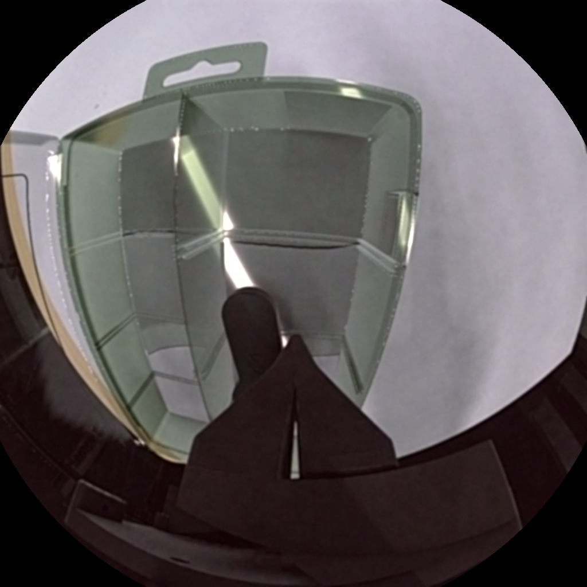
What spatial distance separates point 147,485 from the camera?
71.1 centimetres

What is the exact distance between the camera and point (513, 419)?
0.50m

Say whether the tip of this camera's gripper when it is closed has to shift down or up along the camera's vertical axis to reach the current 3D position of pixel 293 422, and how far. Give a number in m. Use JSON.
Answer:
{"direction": "down", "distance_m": 0.029}

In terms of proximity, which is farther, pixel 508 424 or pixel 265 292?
pixel 508 424

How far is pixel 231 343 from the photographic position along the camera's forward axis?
0.10m

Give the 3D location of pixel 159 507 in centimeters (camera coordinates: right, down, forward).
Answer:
(-73.3, 117.0, 67.9)

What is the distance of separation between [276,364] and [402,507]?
5.9 centimetres

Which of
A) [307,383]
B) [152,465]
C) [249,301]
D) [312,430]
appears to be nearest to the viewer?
[312,430]

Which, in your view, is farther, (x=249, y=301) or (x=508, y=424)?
(x=508, y=424)

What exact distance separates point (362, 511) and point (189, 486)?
3.2cm

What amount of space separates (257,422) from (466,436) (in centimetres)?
104.9

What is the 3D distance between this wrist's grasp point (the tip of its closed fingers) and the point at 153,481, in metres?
1.43

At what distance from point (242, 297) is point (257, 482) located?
0.07 meters

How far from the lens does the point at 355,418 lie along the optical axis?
0.05 metres

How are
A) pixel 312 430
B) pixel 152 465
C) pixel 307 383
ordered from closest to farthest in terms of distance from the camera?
pixel 312 430, pixel 307 383, pixel 152 465

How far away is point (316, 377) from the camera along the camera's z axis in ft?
0.22

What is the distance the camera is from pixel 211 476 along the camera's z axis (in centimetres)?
3.1

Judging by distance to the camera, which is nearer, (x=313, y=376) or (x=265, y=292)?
(x=313, y=376)

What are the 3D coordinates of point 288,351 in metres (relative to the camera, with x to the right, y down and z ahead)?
(-0.002, 0.023, 0.087)

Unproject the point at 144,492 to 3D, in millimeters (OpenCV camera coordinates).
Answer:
(-783, 1042, 666)

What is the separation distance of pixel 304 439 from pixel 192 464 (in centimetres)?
2.4

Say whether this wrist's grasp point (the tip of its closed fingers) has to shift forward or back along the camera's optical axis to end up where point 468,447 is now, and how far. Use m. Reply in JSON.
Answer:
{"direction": "forward", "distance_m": 0.435}

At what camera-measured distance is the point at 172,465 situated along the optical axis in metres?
0.96

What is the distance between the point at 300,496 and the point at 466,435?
104.9 cm

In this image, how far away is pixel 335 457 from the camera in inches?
1.37

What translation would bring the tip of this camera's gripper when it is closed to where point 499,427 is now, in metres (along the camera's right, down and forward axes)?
(0.840, 0.524, 0.415)

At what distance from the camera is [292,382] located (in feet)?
0.21
